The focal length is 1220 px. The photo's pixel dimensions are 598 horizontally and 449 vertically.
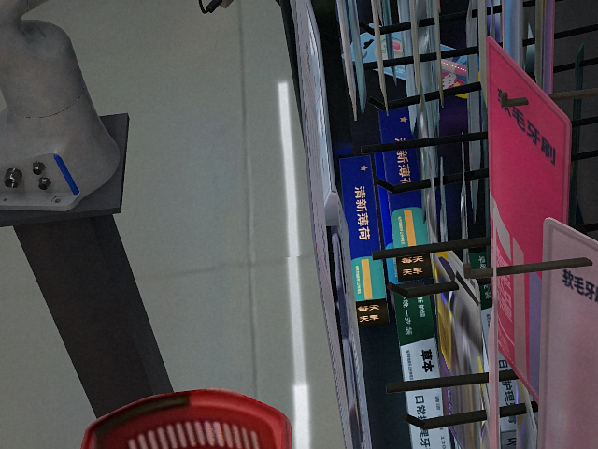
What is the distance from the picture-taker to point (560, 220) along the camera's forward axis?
55.3 cm

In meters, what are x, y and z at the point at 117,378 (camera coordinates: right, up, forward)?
(-0.306, -0.259, 2.054)

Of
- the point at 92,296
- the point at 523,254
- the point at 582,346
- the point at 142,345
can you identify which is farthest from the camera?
the point at 142,345

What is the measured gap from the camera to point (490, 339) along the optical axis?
0.50 meters

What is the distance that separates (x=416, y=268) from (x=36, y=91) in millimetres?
583

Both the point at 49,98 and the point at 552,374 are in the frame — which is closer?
the point at 552,374

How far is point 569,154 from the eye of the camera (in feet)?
1.70

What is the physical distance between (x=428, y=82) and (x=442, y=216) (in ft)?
0.73

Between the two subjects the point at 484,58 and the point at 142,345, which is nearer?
the point at 484,58

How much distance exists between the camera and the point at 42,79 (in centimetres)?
158.8

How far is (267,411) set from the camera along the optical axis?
1.84m

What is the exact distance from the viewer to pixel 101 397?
209.1 centimetres

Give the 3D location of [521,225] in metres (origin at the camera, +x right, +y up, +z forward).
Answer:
(0.108, -0.001, 0.592)

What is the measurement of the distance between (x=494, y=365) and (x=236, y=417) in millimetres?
1425

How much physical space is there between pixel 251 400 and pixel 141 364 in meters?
0.26

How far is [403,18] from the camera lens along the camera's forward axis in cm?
112.5

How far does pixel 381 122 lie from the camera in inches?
57.69
